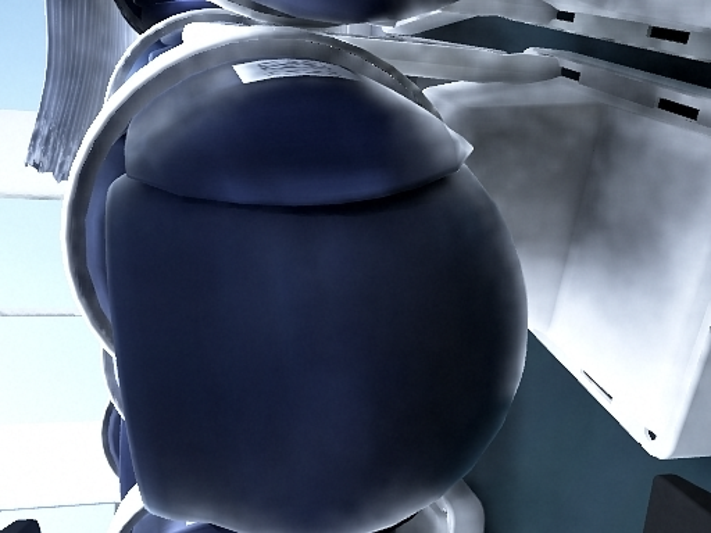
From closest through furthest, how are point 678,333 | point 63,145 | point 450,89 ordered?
point 678,333 < point 450,89 < point 63,145

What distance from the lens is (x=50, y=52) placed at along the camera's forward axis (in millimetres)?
451

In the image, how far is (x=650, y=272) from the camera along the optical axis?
221mm

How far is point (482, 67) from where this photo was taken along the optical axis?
0.891 feet

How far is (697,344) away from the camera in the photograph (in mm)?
207

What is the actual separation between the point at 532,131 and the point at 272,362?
0.162 meters

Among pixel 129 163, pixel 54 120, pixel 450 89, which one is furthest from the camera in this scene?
pixel 54 120

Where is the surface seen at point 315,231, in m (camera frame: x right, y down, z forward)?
(-0.007, -0.006, 0.122)

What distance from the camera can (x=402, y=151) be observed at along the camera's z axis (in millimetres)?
133

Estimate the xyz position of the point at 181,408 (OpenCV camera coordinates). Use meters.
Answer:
(-0.029, 0.024, 0.123)

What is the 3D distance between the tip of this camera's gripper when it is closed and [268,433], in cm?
2.2

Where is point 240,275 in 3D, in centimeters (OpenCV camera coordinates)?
(-1.9, 0.1, 12.0)

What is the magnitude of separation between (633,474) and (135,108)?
20.8 centimetres

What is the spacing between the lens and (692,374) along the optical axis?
209 millimetres

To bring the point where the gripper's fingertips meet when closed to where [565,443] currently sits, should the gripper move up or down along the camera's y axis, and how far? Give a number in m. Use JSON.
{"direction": "down", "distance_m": 0.035}

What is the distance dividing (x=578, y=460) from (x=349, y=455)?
0.200 metres

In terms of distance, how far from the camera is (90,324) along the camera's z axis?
20.2cm

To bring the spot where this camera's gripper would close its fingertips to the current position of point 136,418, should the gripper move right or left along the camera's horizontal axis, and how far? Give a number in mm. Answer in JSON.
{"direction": "left", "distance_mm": 37}

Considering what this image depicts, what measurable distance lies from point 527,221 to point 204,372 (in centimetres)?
16.6

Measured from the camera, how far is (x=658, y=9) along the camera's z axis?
21.9cm

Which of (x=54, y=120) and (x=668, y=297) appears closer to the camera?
(x=668, y=297)

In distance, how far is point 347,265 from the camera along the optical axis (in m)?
0.120

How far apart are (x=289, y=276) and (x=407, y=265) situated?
2.0 centimetres

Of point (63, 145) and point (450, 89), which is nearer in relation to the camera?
point (450, 89)

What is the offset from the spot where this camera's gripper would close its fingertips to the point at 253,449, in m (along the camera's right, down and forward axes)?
(-0.016, -0.008, 0.014)

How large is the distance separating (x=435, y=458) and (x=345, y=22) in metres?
0.090

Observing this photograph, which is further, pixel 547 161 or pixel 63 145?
pixel 63 145
